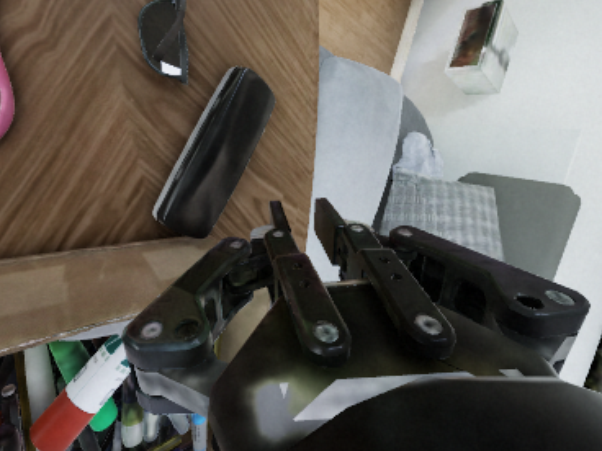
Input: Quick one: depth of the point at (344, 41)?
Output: 161.3 cm
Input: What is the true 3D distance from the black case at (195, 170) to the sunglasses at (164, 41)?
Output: 9.7 cm
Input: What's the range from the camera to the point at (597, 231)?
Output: 139.6 cm
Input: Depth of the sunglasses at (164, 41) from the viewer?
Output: 17.5 cm
